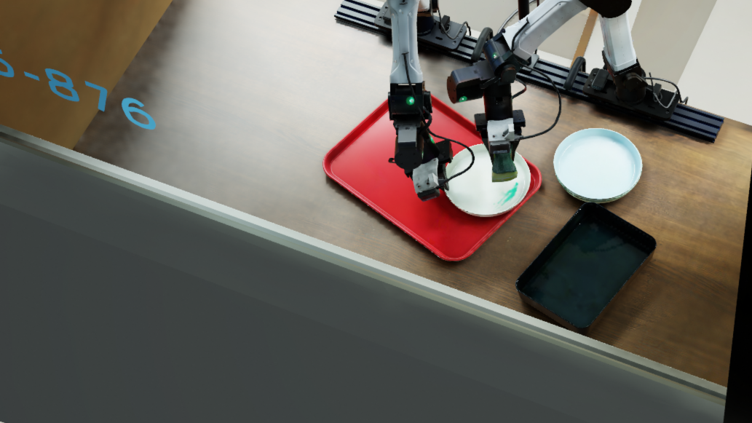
Q1. I need the width of the pale blue plate near x=589, y=177.
A1. 0.18m

Q2. I need the width of the black tray near x=591, y=268.
A2. 0.19m

Q3. What distance is there between the pale blue plate near x=589, y=177 and the black tray near x=591, y=268?
A3. 0.22m

